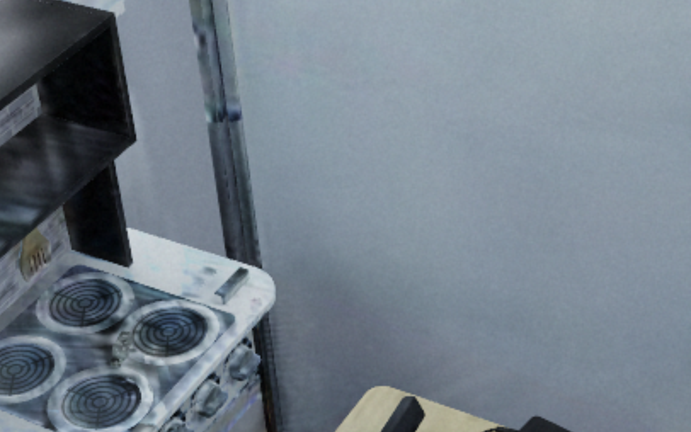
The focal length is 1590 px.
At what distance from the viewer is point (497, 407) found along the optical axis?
2.440 metres

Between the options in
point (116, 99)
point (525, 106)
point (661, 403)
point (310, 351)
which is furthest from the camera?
point (310, 351)

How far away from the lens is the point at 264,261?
243.5 cm

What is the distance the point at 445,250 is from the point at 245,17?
44.1 centimetres

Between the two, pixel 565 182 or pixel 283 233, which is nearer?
pixel 565 182

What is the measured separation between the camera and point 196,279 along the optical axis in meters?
1.961

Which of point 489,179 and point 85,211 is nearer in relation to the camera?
point 85,211

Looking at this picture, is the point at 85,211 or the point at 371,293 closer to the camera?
the point at 85,211

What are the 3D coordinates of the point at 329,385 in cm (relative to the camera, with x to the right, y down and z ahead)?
(-2.6, 27.1, 254.4)

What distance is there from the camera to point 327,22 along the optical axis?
2.139 m

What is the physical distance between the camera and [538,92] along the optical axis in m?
2.086

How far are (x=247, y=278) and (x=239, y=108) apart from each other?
1.305 feet

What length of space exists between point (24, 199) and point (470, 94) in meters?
0.654

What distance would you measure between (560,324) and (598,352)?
6.9 cm

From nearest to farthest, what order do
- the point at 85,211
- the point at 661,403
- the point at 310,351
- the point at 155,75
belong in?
the point at 85,211
the point at 661,403
the point at 310,351
the point at 155,75

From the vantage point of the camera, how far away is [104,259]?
2002mm

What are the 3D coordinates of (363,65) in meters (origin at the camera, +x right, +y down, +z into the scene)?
(0.024, -0.203, 2.159)

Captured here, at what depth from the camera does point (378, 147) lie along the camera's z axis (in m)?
2.230

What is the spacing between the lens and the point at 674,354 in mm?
2259

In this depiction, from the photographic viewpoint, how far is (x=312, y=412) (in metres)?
2.596

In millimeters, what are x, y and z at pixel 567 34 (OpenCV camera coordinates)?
(278, -227, 2022)

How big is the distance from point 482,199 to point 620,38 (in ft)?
1.092

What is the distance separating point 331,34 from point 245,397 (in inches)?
20.33
